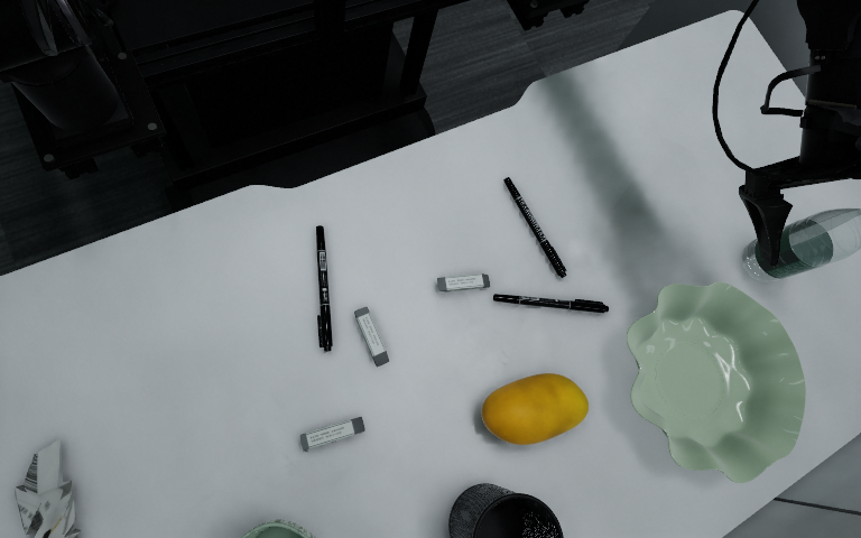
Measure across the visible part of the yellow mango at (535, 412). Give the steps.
Actual span ≈ 6.8 cm
Endpoints: (522, 378), (547, 440)
Span in pixels = √((547 − 522)² + (440 − 378)²) = 67 px
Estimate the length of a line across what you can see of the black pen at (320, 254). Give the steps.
Actual span ≈ 9.2 cm
Endpoints: (319, 225), (324, 304)
Span in pixels = √((324 − 319)² + (304 − 225)²) = 79 px
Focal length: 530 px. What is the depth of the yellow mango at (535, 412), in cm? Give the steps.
Distance = focal length × actual span ÷ span in pixels = 530 × 6.8 ÷ 67 = 53.8 cm
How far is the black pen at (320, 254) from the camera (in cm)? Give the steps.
Distance = focal length × actual span ÷ span in pixels = 530 × 9.2 ÷ 79 = 61.7 cm
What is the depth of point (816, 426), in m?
0.659
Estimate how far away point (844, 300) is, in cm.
71.9
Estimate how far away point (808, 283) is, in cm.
71.6
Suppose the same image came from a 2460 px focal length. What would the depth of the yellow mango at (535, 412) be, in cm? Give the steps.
Distance = focal length × actual span ÷ span in pixels = 2460 × 6.8 ÷ 67 = 249.7 cm
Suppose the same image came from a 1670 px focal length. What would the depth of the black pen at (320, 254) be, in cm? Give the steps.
Distance = focal length × actual span ÷ span in pixels = 1670 × 9.2 ÷ 79 = 194.5 cm
